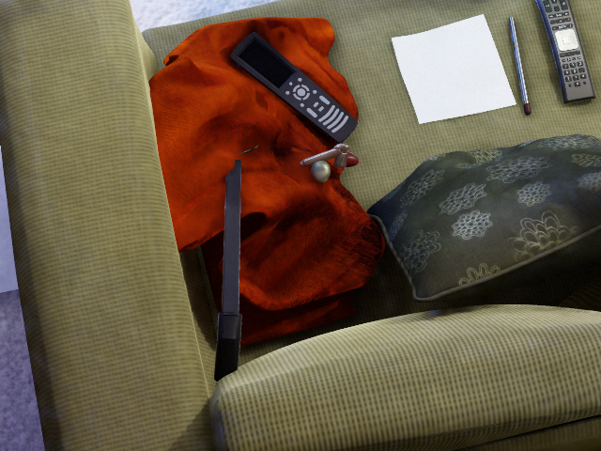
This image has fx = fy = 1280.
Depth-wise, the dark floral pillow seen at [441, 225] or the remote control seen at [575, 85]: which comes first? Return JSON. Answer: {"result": "dark floral pillow"}
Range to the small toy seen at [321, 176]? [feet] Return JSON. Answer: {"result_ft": 6.4}
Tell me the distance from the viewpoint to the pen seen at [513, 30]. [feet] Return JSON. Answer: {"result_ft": 7.0}
